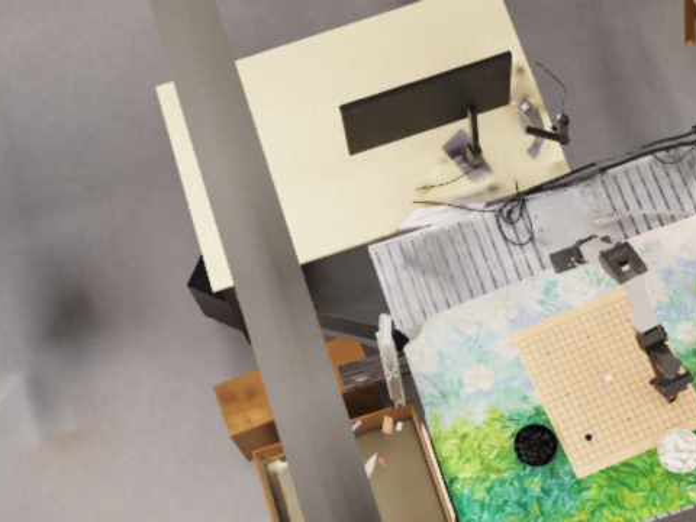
**Question:** Checking: how far is the desk monitor at (x=432, y=94) from my camera right now? A rough figure will do.
**Answer:** Around 4.1 m.

**Question:** For this image, is the spot at pixel (x=235, y=386) less than 10 m away from the camera? Yes or no?
**Answer:** yes

**Question:** Which one is less deep in the scene, the spot at pixel (x=139, y=483) or the spot at pixel (x=509, y=451)?
**Answer:** the spot at pixel (x=509, y=451)

**Question:** Estimate the real-world distance between the desk monitor at (x=432, y=94) and the spot at pixel (x=250, y=70). A rough figure will do.
**Answer:** They're about 0.9 m apart.

**Question:** The spot at pixel (x=193, y=209) is how far from the camera? A rough figure will do.
**Answer:** That's 4.6 m.

**Question:** Is the spot at pixel (x=250, y=70) less than 3 m away from where the picture was taken? Yes or no?
**Answer:** no

